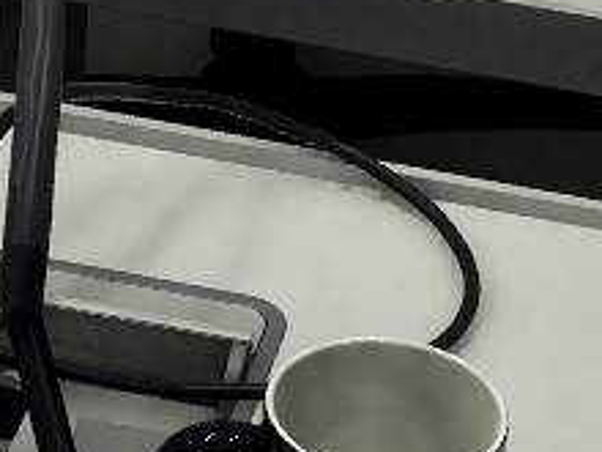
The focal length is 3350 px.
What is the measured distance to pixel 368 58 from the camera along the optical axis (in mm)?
2962

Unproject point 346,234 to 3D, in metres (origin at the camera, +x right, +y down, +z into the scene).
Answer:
(0.018, 0.003, 1.371)

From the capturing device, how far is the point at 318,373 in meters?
1.138

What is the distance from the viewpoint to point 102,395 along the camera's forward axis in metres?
1.311

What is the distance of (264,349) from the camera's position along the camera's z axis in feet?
4.250

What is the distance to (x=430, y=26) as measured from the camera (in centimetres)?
153.3

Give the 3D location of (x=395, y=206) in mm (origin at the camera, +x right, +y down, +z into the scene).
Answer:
(39, -8, 1392)

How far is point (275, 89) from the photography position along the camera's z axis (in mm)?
2543

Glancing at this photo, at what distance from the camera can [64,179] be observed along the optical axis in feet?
4.557

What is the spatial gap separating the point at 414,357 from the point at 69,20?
1.037m

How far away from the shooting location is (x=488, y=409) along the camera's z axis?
44.26 inches

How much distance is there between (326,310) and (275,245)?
1.94 inches

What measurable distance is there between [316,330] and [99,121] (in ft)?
0.526

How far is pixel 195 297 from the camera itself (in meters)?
1.321

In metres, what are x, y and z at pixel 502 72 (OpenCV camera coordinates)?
(0.092, -0.071, 1.538)
